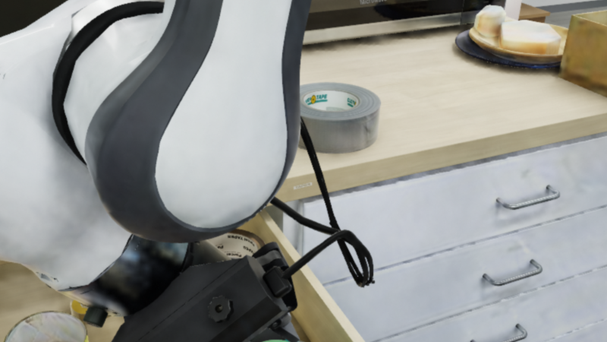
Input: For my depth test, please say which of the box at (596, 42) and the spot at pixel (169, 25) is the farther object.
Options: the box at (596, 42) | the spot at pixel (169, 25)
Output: the box at (596, 42)
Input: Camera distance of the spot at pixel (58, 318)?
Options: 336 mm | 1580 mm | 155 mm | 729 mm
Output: 729 mm
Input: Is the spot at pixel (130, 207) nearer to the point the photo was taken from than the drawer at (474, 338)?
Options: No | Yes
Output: Yes
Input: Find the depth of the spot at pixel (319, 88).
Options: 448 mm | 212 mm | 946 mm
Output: 946 mm
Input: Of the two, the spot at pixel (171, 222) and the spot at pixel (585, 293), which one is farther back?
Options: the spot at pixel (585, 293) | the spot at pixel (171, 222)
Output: the spot at pixel (585, 293)
